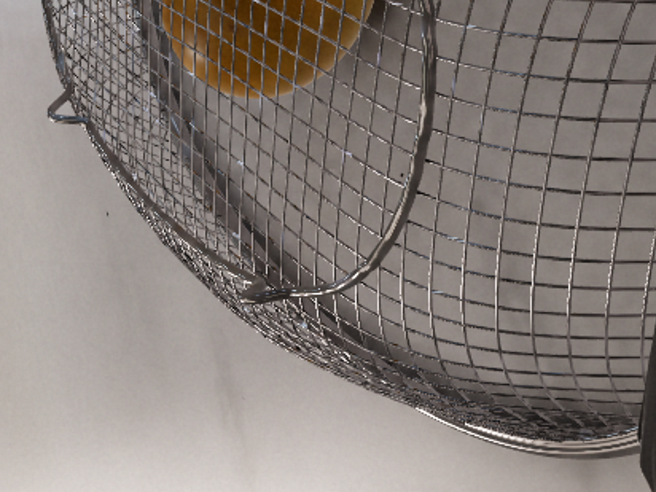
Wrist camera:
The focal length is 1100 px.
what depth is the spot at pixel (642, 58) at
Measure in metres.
around 0.226 metres
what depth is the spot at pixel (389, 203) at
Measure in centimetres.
around 30.9 centimetres
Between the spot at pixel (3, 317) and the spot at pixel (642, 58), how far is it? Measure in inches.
around 21.0 inches
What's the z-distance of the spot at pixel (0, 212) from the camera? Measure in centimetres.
around 65.4 centimetres
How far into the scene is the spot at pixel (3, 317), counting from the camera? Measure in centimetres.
around 68.1 centimetres
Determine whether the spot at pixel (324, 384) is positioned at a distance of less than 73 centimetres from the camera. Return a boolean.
true
